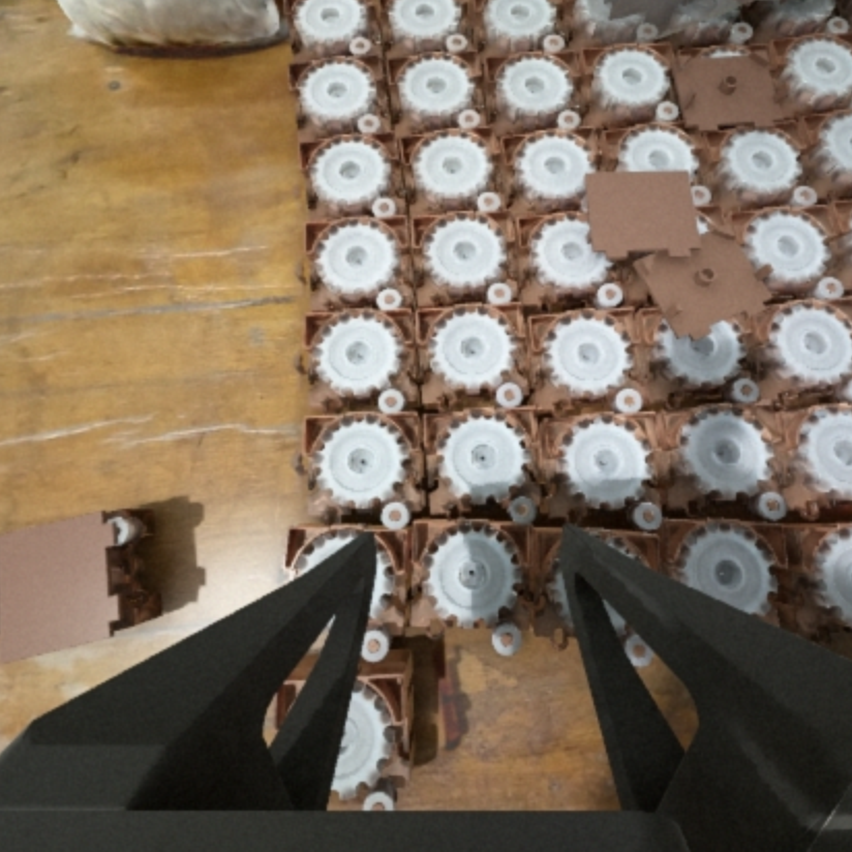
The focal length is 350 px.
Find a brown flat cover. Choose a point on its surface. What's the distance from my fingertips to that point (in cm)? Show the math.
Where the fingertips would meet: at (468, 546), depth ≈ 11.3 cm
Brown flat cover: at (695, 305), depth ≈ 18.4 cm
Ahead = object depth − fingertip depth = 18.4 − 11.3 = 7.1 cm
Right of the fingertips ≈ 12.1 cm
Down from the fingertips ≈ -10.5 cm
Straight-line distance = √(ahead² + right² + down²) = √(7.1² + 12.1² + (-10.5)²) = 17.5 cm
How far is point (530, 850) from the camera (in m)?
0.03
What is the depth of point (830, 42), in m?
0.22
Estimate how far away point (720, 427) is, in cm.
17.7
